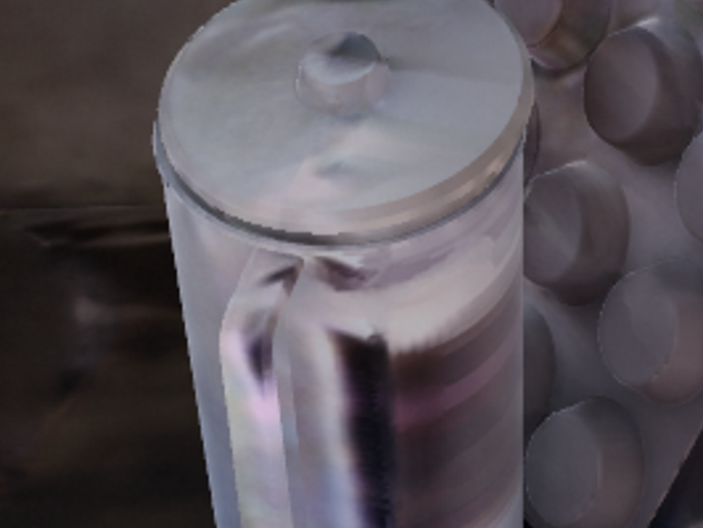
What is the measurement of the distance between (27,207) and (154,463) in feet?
0.628

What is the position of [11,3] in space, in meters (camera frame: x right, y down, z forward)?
(-0.161, -0.123, 2.512)

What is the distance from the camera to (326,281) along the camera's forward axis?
219.5 centimetres

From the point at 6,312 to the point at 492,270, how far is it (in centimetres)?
38.6

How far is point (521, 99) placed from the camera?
220.8 cm

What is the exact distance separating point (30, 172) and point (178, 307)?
0.106 meters

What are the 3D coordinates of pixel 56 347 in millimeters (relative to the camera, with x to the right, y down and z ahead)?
(-140, 40, 2530)

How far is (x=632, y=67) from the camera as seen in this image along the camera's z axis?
93.01 inches

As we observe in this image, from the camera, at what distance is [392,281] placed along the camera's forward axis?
7.213 ft

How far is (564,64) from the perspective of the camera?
95.46 inches

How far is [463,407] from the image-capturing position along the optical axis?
7.458 feet

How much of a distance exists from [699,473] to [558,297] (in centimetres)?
10.2

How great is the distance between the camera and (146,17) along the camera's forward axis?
8.258ft

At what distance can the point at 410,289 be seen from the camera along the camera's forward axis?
2.205 metres

